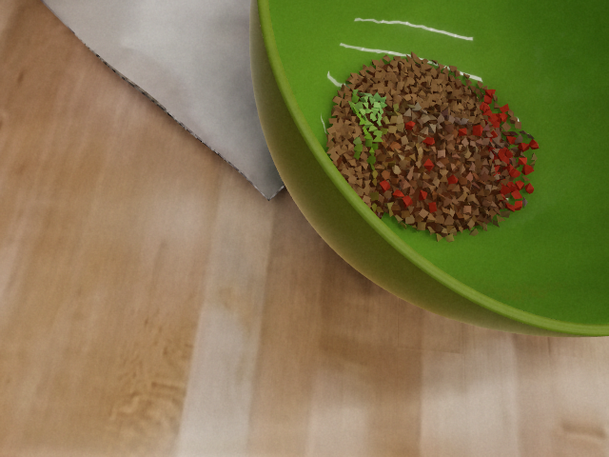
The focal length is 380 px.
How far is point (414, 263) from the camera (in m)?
0.09
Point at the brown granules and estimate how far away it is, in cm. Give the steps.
Pixel: (429, 183)
Endpoints: (333, 105), (520, 190)
Size in the image = sqrt((520 - 333)^2 + (190 - 105)^2) = 205 px
Actual size: about 10.7 cm
Depth = focal length * actual size / size in the image = 380 * 10.7 / 205 = 19.8 cm
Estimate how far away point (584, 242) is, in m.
0.17
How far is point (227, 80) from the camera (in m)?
0.19
